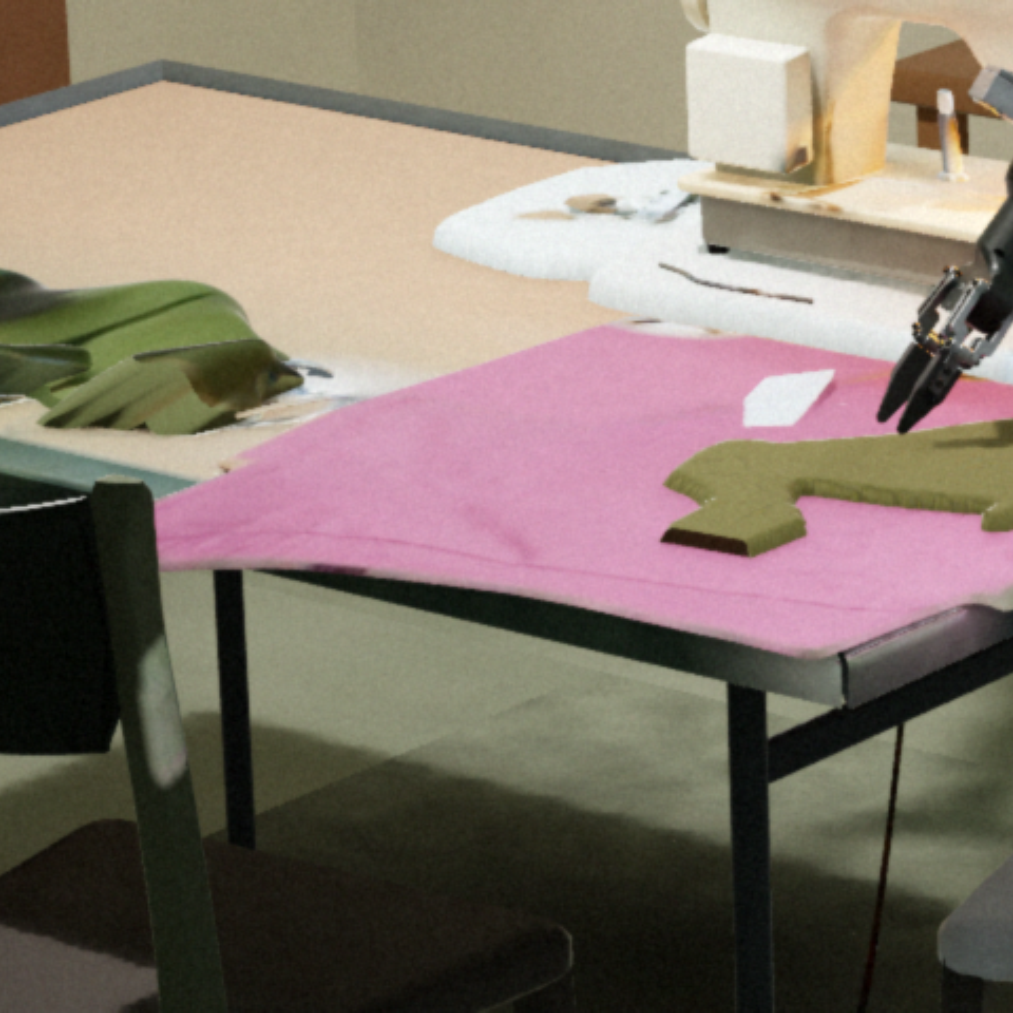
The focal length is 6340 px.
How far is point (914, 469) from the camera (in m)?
4.31
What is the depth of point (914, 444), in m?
4.37
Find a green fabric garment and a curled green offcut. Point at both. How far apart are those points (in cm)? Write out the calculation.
Green fabric garment: at (967, 471), depth ≈ 430.6 cm
Curled green offcut: at (186, 397), depth ≈ 450.2 cm
Difference across the image ≈ 55.1 cm
Depth difference = 450.2 - 430.6 = 19.6 cm
Total distance = √(difference across the image² + depth difference²) = √(55.1² + 19.6²) = 58.5 cm
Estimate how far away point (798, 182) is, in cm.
476.8
